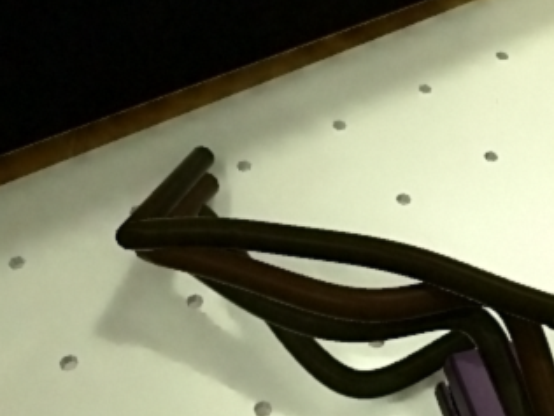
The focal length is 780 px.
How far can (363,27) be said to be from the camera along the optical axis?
33.6cm

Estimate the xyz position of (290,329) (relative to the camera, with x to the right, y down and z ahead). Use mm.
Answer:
(4, 32, 209)

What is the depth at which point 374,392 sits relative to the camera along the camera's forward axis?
0.682ft

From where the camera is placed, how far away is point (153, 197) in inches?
9.03

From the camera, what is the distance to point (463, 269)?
193 mm

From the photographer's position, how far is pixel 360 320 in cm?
19.7

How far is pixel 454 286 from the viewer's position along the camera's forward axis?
19.4cm

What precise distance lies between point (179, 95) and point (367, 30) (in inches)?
3.38

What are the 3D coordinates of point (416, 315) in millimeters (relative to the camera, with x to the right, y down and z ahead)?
(36, 27, 198)

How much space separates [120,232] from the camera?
215 mm

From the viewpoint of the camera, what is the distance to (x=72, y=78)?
0.276 meters

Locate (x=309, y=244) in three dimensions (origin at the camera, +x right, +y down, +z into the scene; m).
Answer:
(0.008, 0.010, 0.202)

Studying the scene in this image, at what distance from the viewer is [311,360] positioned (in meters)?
0.213
